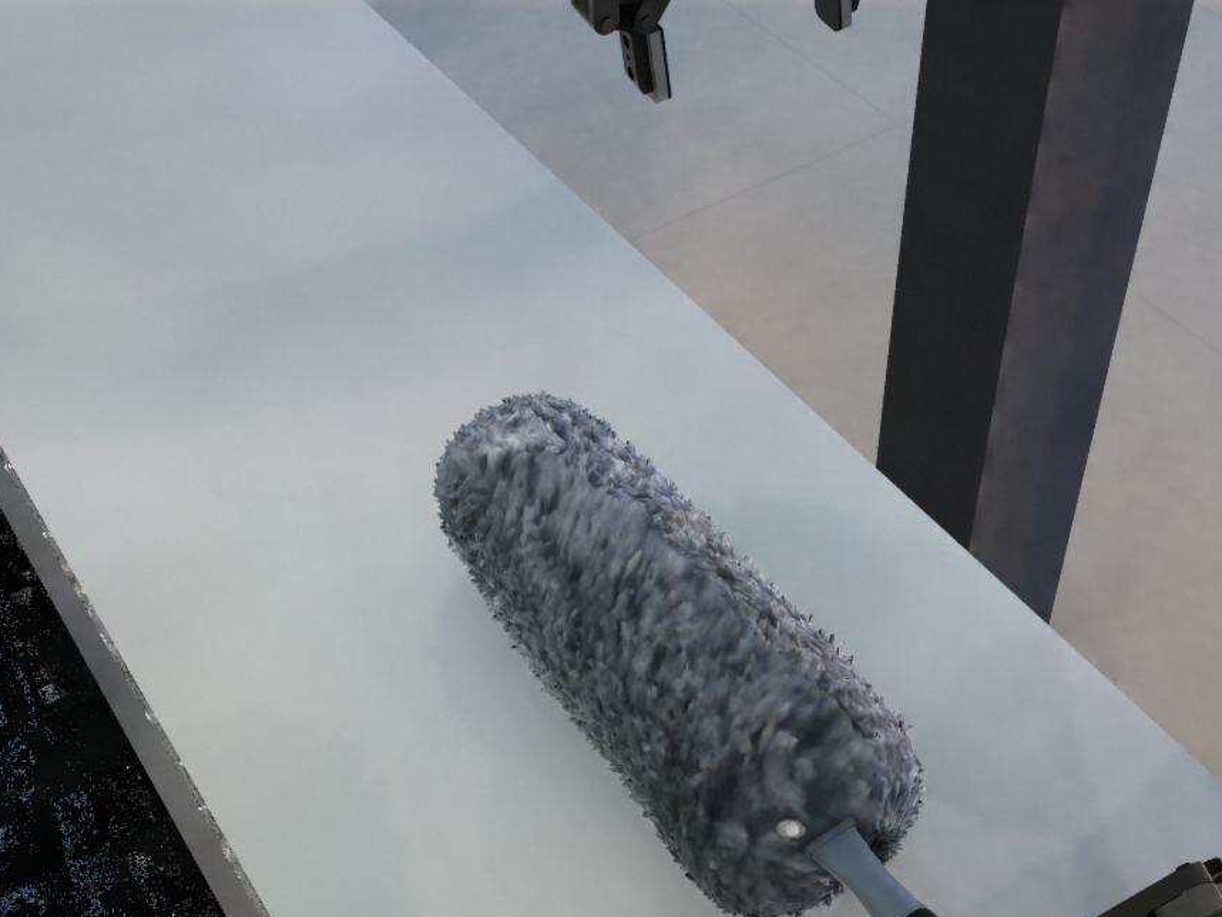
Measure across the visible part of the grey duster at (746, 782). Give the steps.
Real size ≈ 10.8 cm
Edges: (666, 846), (871, 684)
Size in the image = √((871 − 666)² + (846 − 684)²) = 261 px
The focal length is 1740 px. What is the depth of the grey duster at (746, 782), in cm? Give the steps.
Depth = focal length × real size / size in the image = 1740 × 10.8 / 261 = 72.0 cm
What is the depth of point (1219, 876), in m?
0.582
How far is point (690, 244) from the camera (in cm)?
251.4
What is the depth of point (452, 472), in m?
0.826
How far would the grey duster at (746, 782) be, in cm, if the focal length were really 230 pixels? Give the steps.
Depth = focal length × real size / size in the image = 230 × 10.8 / 261 = 9.5 cm
